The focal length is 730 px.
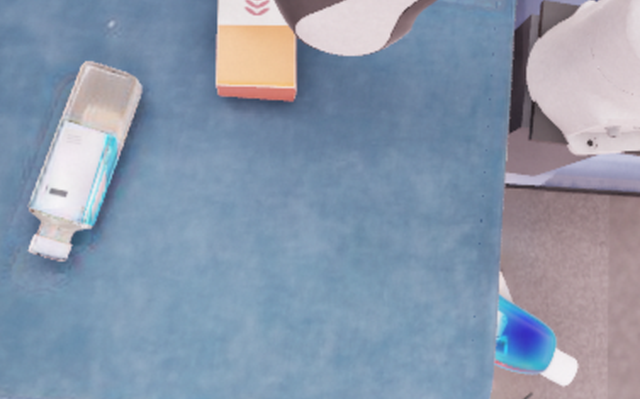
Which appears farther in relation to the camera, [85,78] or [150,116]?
[150,116]

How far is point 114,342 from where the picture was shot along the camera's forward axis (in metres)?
0.79

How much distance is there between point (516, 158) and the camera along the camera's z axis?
3.448 ft

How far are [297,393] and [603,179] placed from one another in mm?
739

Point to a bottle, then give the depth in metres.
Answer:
(77,150), 0.754 metres

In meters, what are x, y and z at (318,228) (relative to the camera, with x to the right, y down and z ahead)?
(-0.002, 0.032, 0.817)

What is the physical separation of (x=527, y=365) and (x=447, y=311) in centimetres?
68.3

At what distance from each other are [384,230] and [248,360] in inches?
8.13

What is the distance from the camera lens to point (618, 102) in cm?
73.6

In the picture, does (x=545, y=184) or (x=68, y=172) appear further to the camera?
(x=545, y=184)

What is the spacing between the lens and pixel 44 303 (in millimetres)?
793

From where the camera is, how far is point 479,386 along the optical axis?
81.3 cm

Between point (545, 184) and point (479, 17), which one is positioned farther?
point (545, 184)

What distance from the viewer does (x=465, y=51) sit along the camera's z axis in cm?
84.5

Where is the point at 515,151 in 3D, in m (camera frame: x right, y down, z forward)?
(0.273, -0.066, 1.001)

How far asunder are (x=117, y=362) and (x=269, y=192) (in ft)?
0.79

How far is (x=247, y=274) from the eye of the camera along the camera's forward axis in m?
0.81

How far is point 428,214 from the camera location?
826 millimetres
